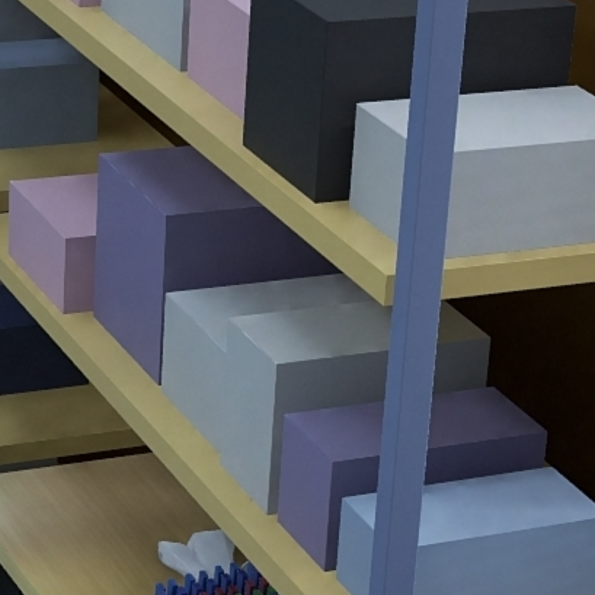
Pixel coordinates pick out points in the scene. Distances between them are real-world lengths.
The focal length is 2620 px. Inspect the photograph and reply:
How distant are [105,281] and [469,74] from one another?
0.600m

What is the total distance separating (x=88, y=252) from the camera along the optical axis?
2.487m

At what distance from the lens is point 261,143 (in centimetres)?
203.1

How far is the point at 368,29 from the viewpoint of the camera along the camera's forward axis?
6.286ft

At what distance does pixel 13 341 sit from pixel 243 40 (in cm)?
99.8

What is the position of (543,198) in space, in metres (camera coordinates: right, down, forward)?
(0.176, -0.071, 1.879)

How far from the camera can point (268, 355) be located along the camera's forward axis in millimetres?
2099

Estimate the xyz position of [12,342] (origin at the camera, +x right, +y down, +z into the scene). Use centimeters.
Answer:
(-32.9, 5.2, 302.6)

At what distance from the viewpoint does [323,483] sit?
2033 millimetres

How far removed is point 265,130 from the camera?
6.629 feet

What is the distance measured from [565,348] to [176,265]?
35.7 centimetres

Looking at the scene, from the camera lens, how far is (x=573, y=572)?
2.022m

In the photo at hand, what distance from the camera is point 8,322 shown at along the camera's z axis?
119.30 inches

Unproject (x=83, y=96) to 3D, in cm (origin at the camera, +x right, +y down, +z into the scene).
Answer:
(-24.0, -22.5, 294.8)

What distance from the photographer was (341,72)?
6.297ft
